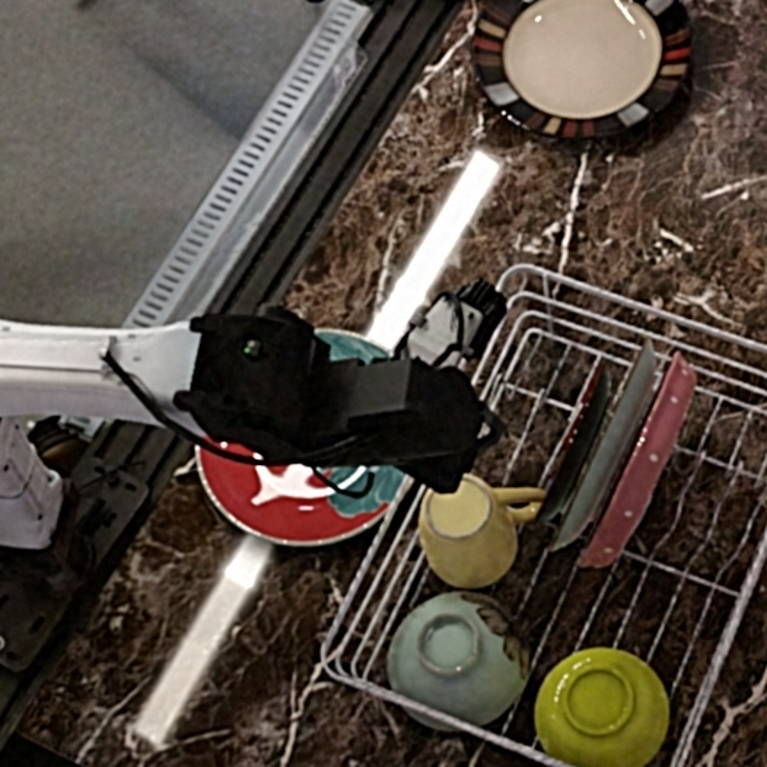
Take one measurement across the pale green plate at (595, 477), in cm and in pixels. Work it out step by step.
Physical span ≈ 17.4 cm
Opposite edges: (566, 545), (654, 354)
Span in pixels = √((654 - 566)² + (545 - 354)²) = 210 px
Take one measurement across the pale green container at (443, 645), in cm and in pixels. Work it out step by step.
Physical span ≈ 11.6 cm
Opposite edges: (399, 627), (524, 680)
Span in pixels = √((524 - 399)² + (680 - 627)²) = 136 px
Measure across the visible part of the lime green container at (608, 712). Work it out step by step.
Physical span ≈ 11.1 cm
Opposite edges: (541, 686), (664, 735)
Span in pixels = √((664 - 541)² + (735 - 686)²) = 132 px
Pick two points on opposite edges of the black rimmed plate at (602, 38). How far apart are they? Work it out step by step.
Physical span ≈ 22.4 cm
Opposite edges: (470, 47), (694, 47)
Span in pixels = 694 - 470 = 224 px
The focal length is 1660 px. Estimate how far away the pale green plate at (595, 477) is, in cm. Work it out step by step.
Depth = focal length · physical span / span in pixels = 1660 · 17.4 / 210 = 137.5 cm
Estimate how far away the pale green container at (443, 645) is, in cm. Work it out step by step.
Depth = focal length · physical span / span in pixels = 1660 · 11.6 / 136 = 141.6 cm
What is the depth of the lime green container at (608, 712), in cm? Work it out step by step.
Depth = focal length · physical span / span in pixels = 1660 · 11.1 / 132 = 139.6 cm
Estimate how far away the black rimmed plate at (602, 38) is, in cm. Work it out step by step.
Depth = focal length · physical span / span in pixels = 1660 · 22.4 / 224 = 166.0 cm
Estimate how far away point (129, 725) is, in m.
1.45
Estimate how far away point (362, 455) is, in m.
1.11
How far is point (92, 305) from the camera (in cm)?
161.6
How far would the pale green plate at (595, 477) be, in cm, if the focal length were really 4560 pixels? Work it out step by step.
Depth = focal length · physical span / span in pixels = 4560 · 17.4 / 210 = 377.8 cm
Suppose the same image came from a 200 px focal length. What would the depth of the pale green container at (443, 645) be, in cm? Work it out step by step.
Depth = focal length · physical span / span in pixels = 200 · 11.6 / 136 = 17.1 cm
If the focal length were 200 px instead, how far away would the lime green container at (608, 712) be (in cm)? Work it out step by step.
Depth = focal length · physical span / span in pixels = 200 · 11.1 / 132 = 16.8 cm
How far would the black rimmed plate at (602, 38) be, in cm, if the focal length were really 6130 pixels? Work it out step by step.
Depth = focal length · physical span / span in pixels = 6130 · 22.4 / 224 = 613.0 cm
